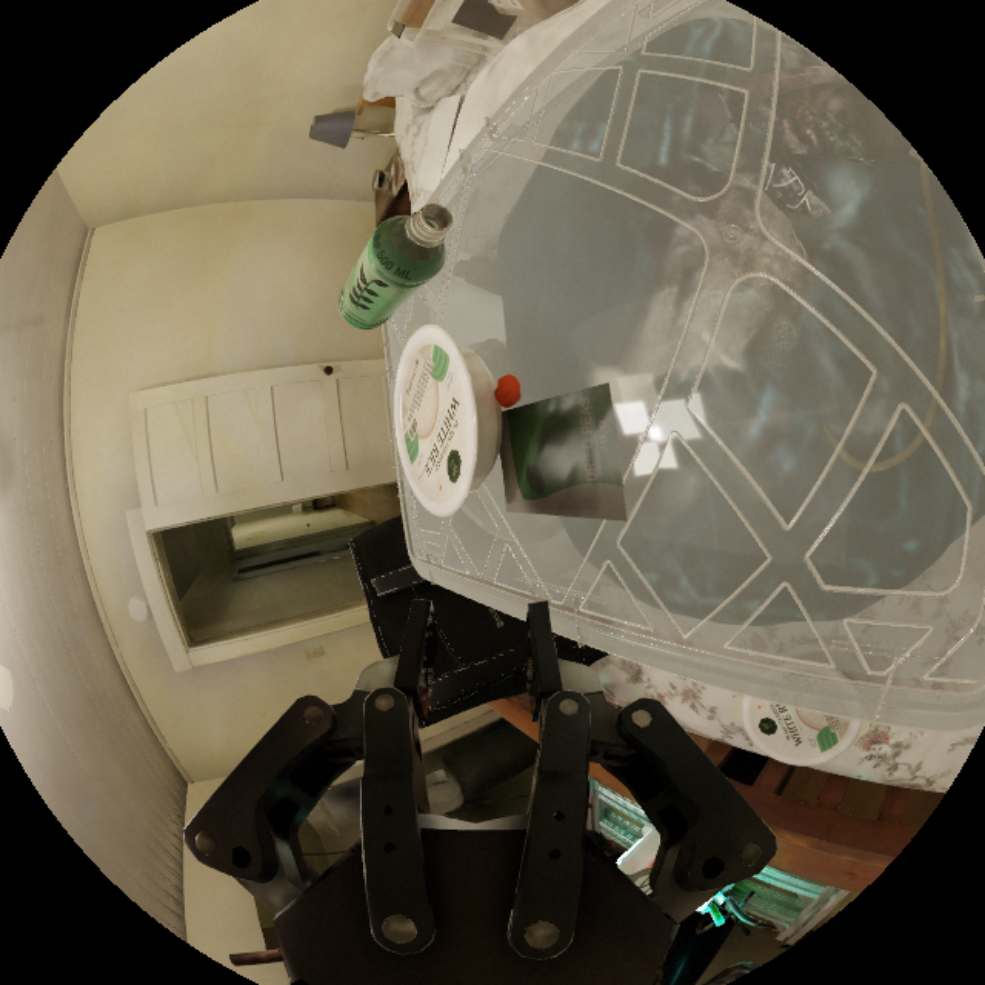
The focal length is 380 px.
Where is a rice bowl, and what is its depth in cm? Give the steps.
Location: (454, 416)
Edge pixels: (447, 331), (447, 516)
Size in the image = 516 - 331 = 185 px
True size ~ 12.3 cm
Distance = focal length * true size / size in the image = 380 * 12.3 / 185 = 25.3 cm
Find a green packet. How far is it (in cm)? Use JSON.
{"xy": [574, 444], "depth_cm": 18.6}
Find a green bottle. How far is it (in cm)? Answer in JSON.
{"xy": [367, 290], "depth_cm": 28.7}
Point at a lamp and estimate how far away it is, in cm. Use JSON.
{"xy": [330, 126], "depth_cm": 91.5}
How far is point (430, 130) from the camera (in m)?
0.687
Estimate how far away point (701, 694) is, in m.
0.401
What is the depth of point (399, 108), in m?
0.760
